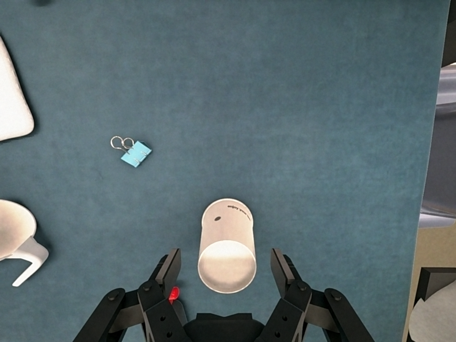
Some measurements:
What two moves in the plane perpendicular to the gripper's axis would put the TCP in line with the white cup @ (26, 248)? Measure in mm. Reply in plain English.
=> The gripper should go 261 millimetres left and 28 millimetres down.
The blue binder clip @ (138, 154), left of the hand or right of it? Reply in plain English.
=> From what I can see, left.
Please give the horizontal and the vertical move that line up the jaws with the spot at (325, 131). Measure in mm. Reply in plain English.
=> Jog 133 millimetres right and 123 millimetres up.
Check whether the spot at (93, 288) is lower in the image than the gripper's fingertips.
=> Yes.
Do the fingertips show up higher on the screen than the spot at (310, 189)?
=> No.
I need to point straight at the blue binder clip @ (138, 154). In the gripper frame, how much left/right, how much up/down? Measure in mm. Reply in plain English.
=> To center the blue binder clip @ (138, 154) on the tool axis, the gripper moves 116 millimetres left and 93 millimetres up.
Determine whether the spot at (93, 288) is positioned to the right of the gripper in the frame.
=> No.
